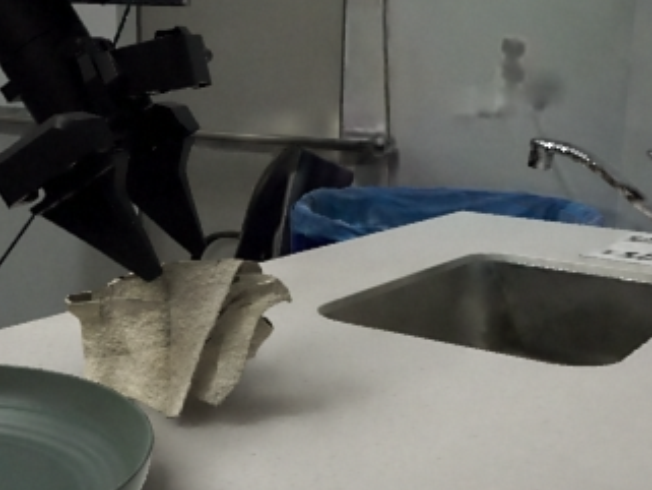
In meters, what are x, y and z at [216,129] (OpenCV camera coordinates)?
(-0.267, -0.281, 2.449)

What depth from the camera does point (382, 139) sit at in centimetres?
216.0

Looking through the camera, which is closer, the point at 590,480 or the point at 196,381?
the point at 590,480

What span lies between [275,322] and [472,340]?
1.365 ft

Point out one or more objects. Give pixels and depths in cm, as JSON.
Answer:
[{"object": "beige cloth", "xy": [181, 322], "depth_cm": 61.3}]

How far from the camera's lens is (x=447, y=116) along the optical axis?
83.56 inches

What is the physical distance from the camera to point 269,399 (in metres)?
0.643

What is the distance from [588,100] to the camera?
1.955m

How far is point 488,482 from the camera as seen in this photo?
1.729ft

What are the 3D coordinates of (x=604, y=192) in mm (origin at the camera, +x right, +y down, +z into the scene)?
(540, -102, 1962)

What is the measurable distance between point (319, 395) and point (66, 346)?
21.0 cm

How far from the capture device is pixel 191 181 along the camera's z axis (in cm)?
251.5

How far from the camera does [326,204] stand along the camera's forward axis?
189.4 cm

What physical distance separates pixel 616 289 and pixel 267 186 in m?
0.954

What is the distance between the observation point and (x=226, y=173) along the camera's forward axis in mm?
2451

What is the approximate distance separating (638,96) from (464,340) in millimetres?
898
